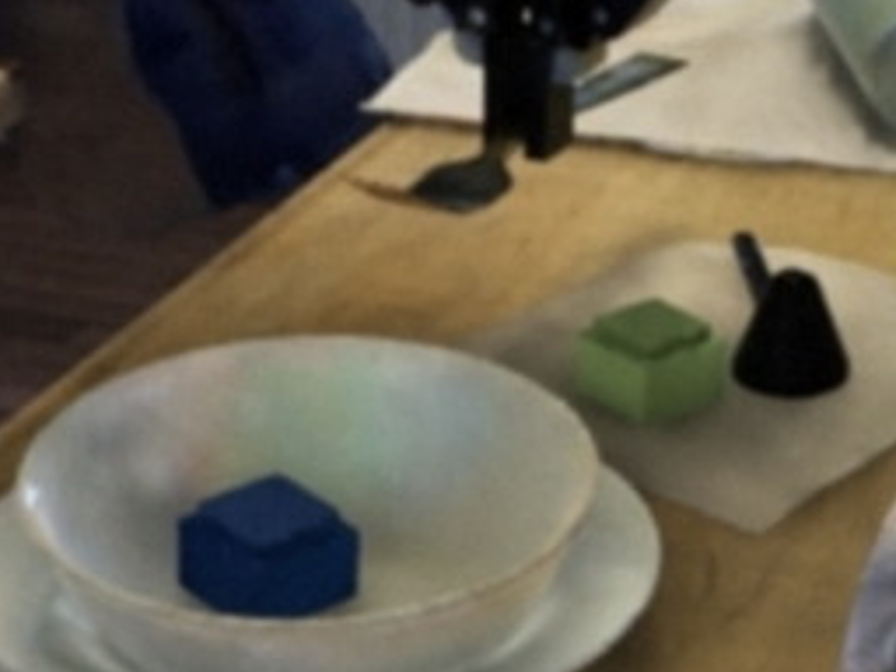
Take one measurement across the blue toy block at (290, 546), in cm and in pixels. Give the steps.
Actual span ≈ 4.4 cm
Edges: (178, 546), (359, 546)
Apparent span = 359 − 178 = 181 px
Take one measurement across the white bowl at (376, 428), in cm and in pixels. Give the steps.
Actual span ≈ 13.0 cm
Edges: (21, 521), (588, 521)
Apparent span = 588 − 21 = 567 px
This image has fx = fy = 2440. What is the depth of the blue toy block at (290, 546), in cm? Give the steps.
Depth = focal length × actual span / apparent span = 2440 × 4.4 / 181 = 59.3 cm
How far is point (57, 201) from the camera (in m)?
1.29
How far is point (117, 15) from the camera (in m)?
1.21
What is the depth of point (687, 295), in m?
0.79
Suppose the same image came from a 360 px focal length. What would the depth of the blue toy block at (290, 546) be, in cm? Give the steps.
Depth = focal length × actual span / apparent span = 360 × 4.4 / 181 = 8.8 cm
